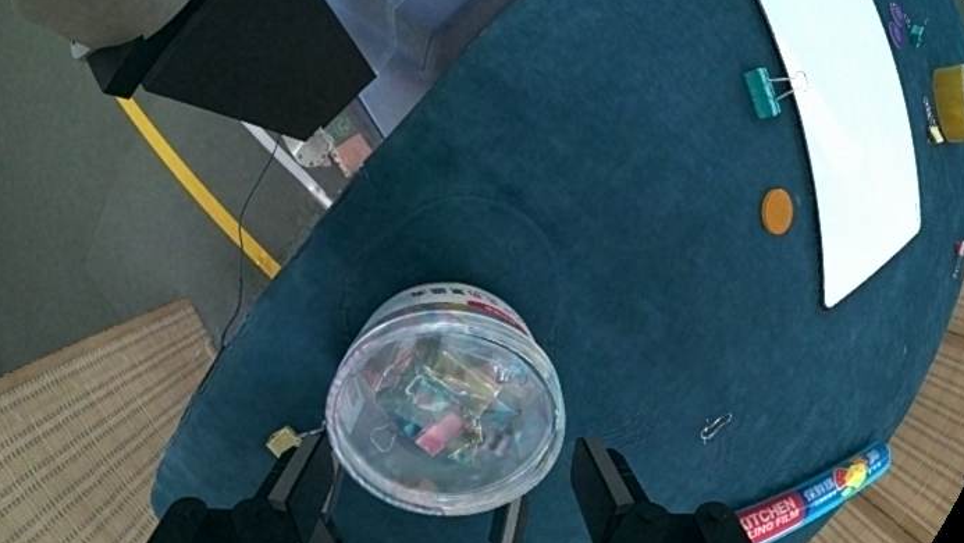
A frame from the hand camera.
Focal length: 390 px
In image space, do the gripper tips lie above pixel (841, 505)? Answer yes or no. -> yes
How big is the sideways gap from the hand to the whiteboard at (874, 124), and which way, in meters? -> right by 0.372
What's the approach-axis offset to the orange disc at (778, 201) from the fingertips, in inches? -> 3.3
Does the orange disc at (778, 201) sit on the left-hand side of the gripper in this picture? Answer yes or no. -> no
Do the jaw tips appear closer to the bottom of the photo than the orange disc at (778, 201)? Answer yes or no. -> yes
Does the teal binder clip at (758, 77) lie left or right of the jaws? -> right
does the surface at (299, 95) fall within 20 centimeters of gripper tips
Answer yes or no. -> no
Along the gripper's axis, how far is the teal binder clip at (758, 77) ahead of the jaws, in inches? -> 3.1
